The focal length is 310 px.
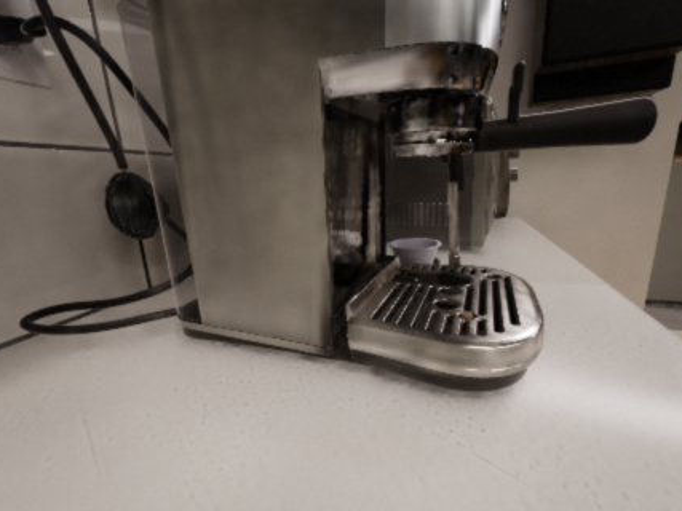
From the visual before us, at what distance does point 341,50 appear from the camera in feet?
0.616

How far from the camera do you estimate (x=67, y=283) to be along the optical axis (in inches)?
14.93

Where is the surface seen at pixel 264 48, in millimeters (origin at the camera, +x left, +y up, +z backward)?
(50, 136, -205)

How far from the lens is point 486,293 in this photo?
27.5 cm

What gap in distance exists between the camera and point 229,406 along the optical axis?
22.1 cm

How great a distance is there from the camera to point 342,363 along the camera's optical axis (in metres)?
0.263

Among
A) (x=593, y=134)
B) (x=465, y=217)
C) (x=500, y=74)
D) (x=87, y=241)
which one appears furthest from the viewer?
(x=500, y=74)

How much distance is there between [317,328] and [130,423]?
13.9 cm

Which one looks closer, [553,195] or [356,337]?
[356,337]

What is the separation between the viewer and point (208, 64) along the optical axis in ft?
0.735

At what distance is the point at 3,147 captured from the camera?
32.3 centimetres

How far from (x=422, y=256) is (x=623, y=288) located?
0.917 metres

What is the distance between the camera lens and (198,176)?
255 millimetres

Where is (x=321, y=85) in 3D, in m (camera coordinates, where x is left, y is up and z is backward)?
(0.012, 0.109, -0.199)

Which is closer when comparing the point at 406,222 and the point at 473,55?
the point at 473,55

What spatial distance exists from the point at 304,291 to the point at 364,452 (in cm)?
11.7

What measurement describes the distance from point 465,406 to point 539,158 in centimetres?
98.2
